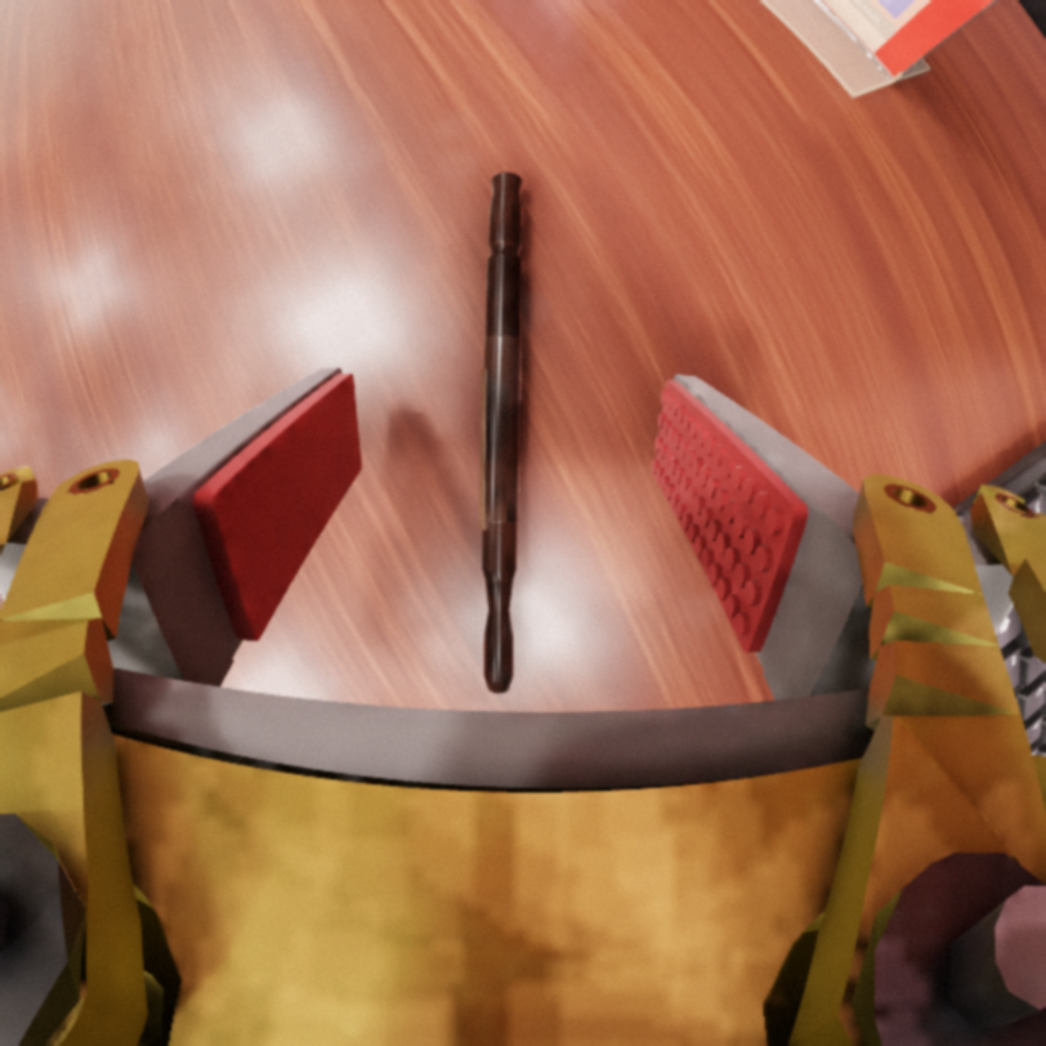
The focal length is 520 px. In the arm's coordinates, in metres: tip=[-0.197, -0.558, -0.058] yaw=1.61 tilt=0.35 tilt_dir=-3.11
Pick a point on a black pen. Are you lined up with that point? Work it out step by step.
Black pen: pixel (500, 281)
Where the gripper would land: (507, 418)
Error right in the picture: about -0.003 m
Error up in the picture: about 0.033 m
Picture right, in the arm's axes = (cos(yaw), sin(yaw)) = (cos(1.61), sin(1.61)) = (-0.039, 0.999)
Picture up, in the arm's axes = (-sin(yaw), cos(yaw)) = (-0.999, -0.039)
Move = error right * picture right + error up * picture up = -0.003 * (-0.039, 0.999) + 0.033 * (-0.999, -0.039) = (-0.033, -0.004) m
Goal = tip + move = (-0.197, -0.558) + (-0.033, -0.004) = (-0.230, -0.562) m
Length of the move = sqrt((-0.033)^2 + (-0.004)^2) = 0.033 m
Lined up (within 0.02 m)? 0.033 >= 0.02, so no
